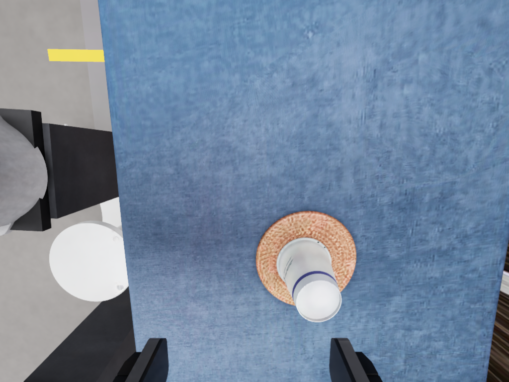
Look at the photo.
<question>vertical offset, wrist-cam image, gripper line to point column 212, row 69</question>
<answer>Offset is 200 millimeters up.</answer>
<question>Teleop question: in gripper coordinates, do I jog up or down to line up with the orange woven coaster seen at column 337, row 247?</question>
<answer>Move the gripper down.</answer>
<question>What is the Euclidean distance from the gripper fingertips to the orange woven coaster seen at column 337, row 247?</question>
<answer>Approximately 287 millimeters.</answer>
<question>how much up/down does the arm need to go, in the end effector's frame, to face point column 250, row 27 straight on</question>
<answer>253 millimeters up in the wrist view.</answer>
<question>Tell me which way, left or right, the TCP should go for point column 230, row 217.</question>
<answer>Left, that's it.</answer>
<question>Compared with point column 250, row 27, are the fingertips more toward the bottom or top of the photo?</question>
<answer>The fingertips are nearer the bottom of the photo than point column 250, row 27.</answer>
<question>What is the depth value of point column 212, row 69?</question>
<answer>Close to 330 millimeters.</answer>
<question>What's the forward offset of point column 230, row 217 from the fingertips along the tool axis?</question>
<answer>Point column 230, row 217: 253 millimeters.</answer>
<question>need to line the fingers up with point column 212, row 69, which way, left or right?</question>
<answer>Going by the photo, left.</answer>
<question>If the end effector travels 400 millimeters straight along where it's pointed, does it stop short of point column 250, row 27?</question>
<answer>No.</answer>
